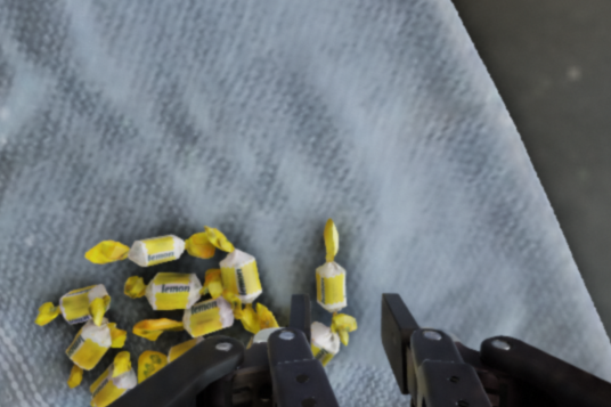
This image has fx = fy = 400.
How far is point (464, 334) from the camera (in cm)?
20.4
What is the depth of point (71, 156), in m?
0.19
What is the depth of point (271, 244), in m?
0.20
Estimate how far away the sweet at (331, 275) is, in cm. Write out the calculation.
Actual size ≈ 4.4 cm
Opposite edges: (331, 218), (331, 312)
Size in the image = 312 - 218 = 94 px
Depth = focal length · actual size / size in the image = 400 · 4.4 / 94 = 18.7 cm
